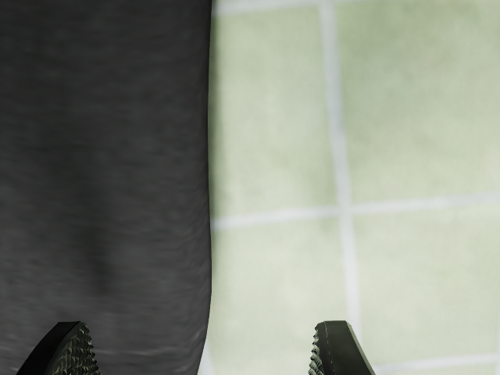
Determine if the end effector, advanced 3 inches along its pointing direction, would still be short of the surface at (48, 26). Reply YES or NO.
NO.
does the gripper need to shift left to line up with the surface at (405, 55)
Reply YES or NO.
NO.
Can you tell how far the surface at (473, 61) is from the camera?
I'd estimate 4.4 inches.
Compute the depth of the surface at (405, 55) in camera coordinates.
Around 4.4 inches.
